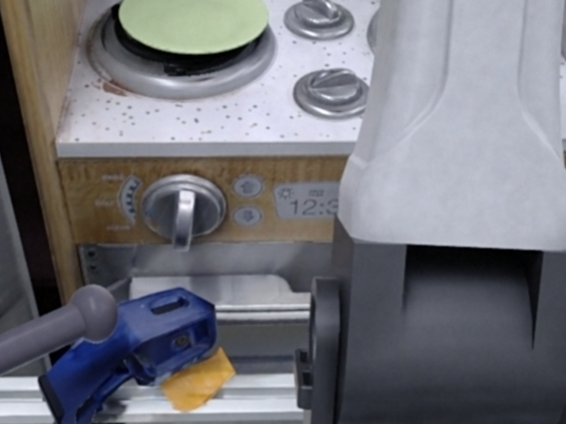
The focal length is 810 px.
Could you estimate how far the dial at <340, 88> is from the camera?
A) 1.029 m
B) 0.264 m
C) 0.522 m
C
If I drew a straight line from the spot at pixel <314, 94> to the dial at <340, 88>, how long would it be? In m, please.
0.017 m
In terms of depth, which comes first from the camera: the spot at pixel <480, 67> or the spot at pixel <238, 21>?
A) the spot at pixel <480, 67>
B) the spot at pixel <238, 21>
A
